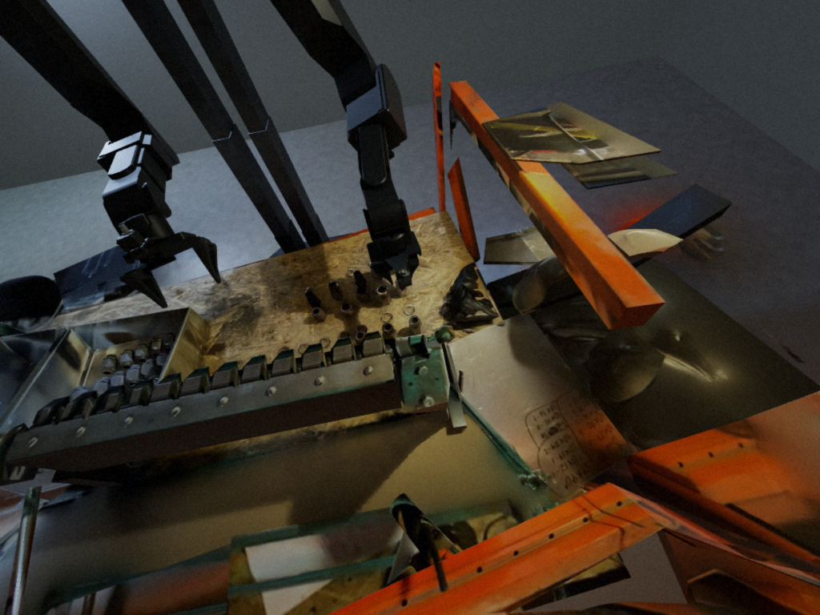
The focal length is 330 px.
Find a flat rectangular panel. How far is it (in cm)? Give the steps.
Location: (520, 395)
Edges: (490, 435), (573, 372)
Span in pixels = sqrt((573 - 490)^2 + (435 - 372)^2) = 104 px
True span: about 20.0 cm
Distance = focal length * true span / span in pixels = 330 * 20.0 / 104 = 63.5 cm
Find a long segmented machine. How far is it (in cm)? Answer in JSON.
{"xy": [205, 403], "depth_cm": 44.9}
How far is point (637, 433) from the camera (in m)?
0.610
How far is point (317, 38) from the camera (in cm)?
59.0
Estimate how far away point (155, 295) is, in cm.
59.8
